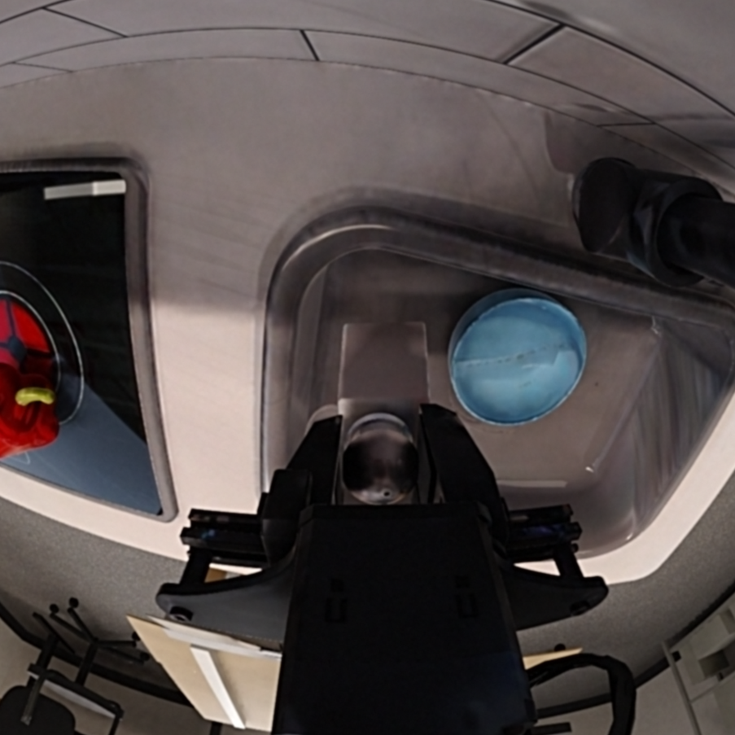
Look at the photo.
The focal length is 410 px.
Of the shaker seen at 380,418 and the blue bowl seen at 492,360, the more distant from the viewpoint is the blue bowl.
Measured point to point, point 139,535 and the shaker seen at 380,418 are 221 millimeters apart.
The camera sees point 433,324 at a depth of 231 millimeters.
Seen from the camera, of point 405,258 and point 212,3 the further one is point 405,258.
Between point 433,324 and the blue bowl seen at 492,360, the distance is 43 millimeters.
